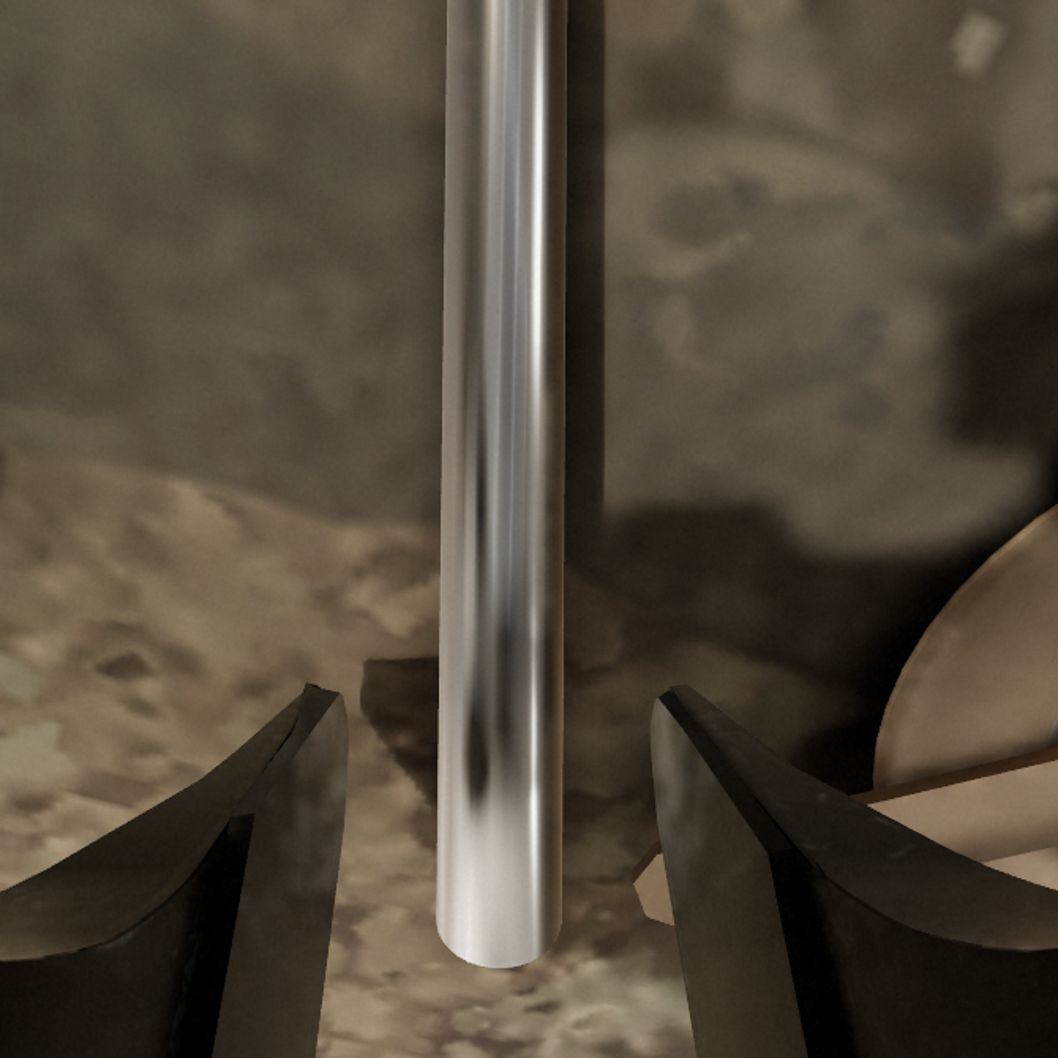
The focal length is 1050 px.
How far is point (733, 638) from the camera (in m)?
0.16
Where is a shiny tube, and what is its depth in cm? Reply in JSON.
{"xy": [517, 324], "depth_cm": 11.6}
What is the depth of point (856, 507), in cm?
14.5
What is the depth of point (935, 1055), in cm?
6.4
